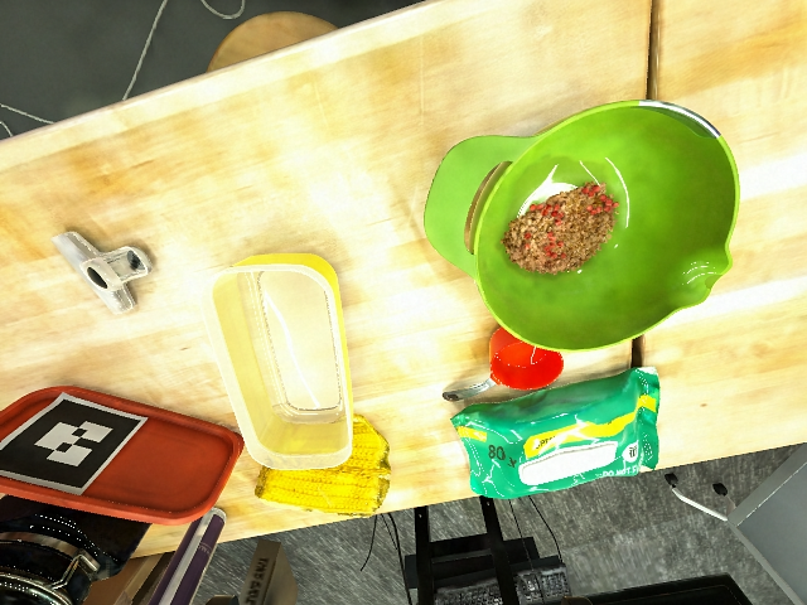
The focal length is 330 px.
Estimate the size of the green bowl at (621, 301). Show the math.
True size: about 20.4 cm
Edge pixels: (452, 264), (740, 192)
Apparent size = sqrt((740 - 452)^2 + (264 - 192)^2) = 297 px
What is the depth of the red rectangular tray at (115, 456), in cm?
36.4
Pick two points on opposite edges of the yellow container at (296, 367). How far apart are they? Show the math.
True size: about 11.9 cm
Edge pixels: (220, 371), (347, 353)
Apparent size = sqrt((347 - 220)^2 + (371 - 353)^2) = 128 px
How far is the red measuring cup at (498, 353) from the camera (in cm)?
37.3
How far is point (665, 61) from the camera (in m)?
0.27
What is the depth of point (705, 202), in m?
0.25
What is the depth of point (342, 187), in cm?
30.3
